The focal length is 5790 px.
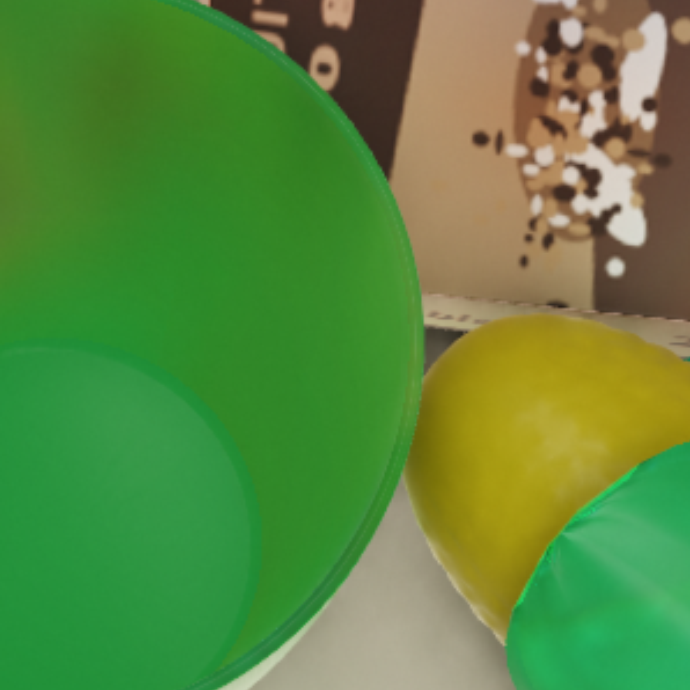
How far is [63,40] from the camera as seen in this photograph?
22.90 inches

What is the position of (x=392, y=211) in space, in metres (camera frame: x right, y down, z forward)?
(0.005, -0.013, 0.564)

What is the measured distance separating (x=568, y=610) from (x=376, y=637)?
4.5cm

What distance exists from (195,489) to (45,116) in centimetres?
5.9

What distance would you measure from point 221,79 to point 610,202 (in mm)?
68

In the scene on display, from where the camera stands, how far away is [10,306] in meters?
0.64

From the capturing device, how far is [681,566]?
597 millimetres

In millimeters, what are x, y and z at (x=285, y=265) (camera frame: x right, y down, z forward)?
(-6, -8, 601)

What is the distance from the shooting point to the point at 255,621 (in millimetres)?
628

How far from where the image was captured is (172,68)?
0.58 meters

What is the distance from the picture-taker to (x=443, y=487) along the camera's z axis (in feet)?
2.00

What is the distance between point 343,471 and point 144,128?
41 mm

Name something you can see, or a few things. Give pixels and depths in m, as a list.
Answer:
- green plastic cup (147,457): 0.639 m

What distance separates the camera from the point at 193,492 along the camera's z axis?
0.64m

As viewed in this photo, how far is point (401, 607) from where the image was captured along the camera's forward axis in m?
0.64
